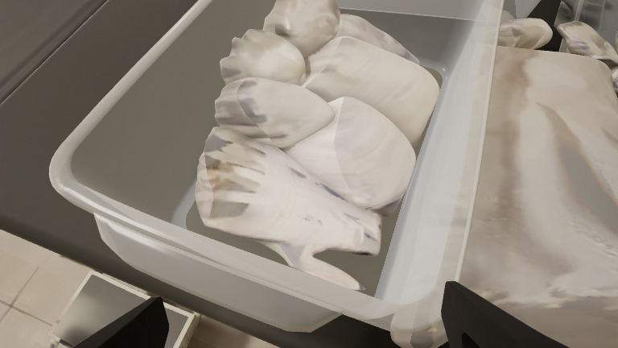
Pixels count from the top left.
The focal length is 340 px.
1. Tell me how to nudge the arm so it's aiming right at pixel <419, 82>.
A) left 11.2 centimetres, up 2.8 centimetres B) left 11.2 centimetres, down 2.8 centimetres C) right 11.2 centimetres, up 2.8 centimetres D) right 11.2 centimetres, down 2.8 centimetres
C
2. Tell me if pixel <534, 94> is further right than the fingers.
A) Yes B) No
A
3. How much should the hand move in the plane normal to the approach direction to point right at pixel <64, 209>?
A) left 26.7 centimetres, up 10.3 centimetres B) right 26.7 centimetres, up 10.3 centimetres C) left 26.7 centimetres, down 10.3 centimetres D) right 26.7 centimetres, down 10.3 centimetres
C
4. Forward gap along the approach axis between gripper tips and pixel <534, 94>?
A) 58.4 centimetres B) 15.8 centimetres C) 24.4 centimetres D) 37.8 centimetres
C
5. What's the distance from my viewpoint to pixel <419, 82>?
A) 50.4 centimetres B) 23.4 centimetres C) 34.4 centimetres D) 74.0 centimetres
C
